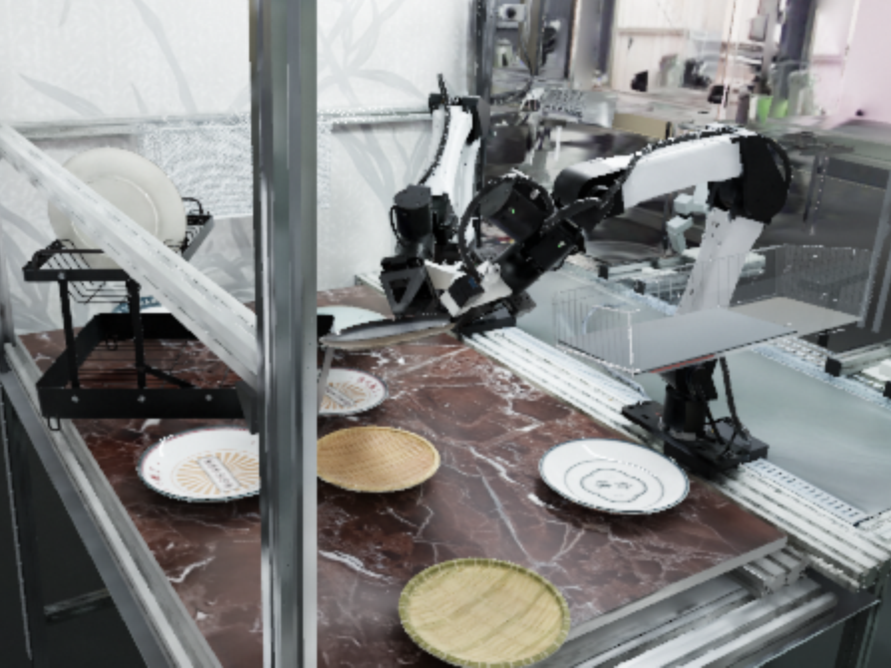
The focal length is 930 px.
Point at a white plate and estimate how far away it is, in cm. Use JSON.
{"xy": [648, 489], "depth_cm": 126.3}
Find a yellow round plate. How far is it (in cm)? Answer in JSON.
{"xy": [451, 629], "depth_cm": 96.3}
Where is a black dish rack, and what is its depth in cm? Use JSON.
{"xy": [158, 405], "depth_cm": 134.2}
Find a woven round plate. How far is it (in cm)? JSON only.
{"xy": [375, 449], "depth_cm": 131.5}
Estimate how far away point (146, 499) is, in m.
1.177
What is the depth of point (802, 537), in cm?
118.5
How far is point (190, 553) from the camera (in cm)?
107.6
